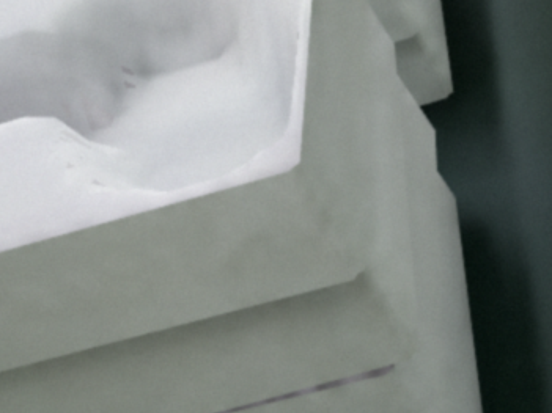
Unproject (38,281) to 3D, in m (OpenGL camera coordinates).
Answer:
(-0.037, -0.012, -0.243)

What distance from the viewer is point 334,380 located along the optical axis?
25.5 centimetres

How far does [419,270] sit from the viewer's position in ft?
0.94

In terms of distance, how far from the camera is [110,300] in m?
0.24

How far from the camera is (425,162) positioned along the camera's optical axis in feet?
1.05

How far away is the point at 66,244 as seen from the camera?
23.9 centimetres

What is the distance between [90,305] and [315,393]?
0.04 metres

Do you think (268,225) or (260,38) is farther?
(260,38)

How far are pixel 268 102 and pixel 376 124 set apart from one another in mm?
21

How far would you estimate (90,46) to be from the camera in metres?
0.30

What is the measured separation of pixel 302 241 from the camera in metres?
0.23

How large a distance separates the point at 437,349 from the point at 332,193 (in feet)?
0.18

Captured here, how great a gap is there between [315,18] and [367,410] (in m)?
0.07

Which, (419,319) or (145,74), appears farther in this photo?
(145,74)

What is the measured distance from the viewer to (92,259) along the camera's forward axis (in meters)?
0.24

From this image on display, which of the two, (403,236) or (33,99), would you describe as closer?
(403,236)

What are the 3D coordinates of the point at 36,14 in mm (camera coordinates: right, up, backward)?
(-46, 37, -301)
